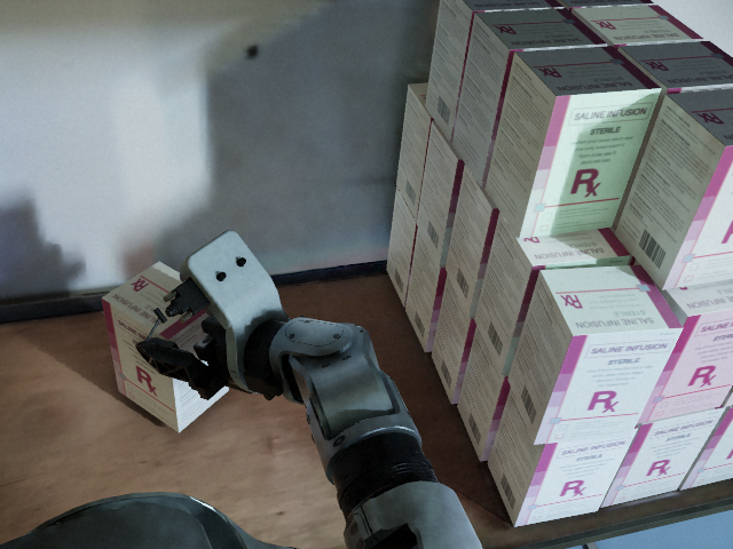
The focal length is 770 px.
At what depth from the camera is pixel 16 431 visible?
65.4cm

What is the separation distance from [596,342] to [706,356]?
0.106 meters

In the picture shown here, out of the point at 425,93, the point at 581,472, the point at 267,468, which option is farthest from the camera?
the point at 425,93

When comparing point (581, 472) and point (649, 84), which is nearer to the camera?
point (649, 84)

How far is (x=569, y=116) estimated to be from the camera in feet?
1.576

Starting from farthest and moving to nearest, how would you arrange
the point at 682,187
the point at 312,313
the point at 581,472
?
the point at 312,313
the point at 581,472
the point at 682,187

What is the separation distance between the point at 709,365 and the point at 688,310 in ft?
0.223

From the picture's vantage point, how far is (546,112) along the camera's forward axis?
480mm

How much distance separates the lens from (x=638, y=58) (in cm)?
51.7

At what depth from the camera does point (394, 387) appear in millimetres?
471

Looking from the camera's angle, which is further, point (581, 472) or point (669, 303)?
point (581, 472)

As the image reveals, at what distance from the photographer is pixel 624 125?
49.8 centimetres

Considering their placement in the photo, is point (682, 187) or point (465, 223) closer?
point (682, 187)

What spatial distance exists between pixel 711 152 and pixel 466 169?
0.662ft

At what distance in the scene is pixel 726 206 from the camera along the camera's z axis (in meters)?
0.472

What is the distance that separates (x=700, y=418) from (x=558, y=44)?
30.1 centimetres

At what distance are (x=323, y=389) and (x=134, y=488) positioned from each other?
25.2 centimetres

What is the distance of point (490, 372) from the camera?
61.9 cm

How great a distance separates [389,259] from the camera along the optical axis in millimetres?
830

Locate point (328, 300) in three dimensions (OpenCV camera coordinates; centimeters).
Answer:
(-4.0, 2.7, 80.6)

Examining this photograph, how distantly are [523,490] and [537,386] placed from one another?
0.356ft

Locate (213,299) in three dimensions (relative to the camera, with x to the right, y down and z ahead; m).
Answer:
(-0.105, 0.017, 0.525)

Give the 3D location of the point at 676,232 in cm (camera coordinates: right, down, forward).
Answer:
(19.7, -2.7, 48.8)
